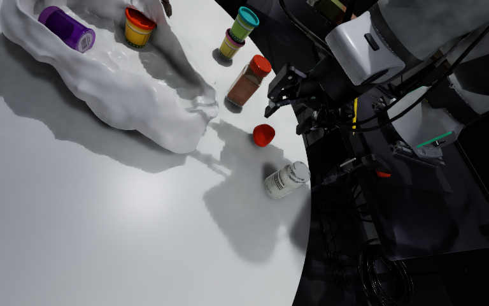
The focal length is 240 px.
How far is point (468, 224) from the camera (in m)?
0.709
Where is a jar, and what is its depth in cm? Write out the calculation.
Position in the image: (246, 76)
Edges: (235, 79), (254, 93)
Span in pixels = √((254 − 235)² + (93 − 79)²) = 24 px
True span ≈ 5.1 cm
Depth = focal length × true span / span in pixels = 240 × 5.1 / 24 = 51.0 cm
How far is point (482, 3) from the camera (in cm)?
21.0
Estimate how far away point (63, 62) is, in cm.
27.6
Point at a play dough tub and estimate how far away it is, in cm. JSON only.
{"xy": [139, 39], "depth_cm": 43.8}
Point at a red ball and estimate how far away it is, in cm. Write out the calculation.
Position in the image: (268, 133)
Edges: (254, 142), (271, 126)
Span in pixels = √((271 − 254)² + (142 − 126)²) = 23 px
True span ≈ 4.7 cm
Depth = focal length × true span / span in pixels = 240 × 4.7 / 23 = 49.0 cm
